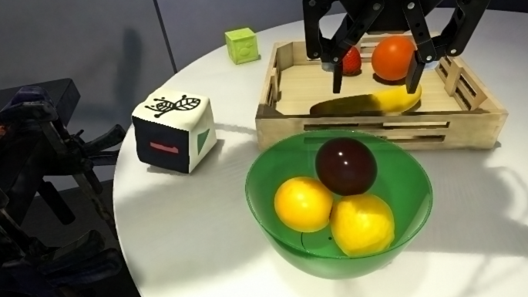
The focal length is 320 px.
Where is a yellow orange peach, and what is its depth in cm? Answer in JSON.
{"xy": [315, 207], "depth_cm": 28.8}
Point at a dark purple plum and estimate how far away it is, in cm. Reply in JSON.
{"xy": [346, 163], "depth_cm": 28.5}
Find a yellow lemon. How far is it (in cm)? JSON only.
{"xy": [351, 214], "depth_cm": 27.9}
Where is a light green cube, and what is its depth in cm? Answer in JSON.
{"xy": [237, 51], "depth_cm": 66.5}
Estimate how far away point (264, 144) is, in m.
0.438
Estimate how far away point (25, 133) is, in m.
0.477
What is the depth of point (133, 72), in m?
1.305
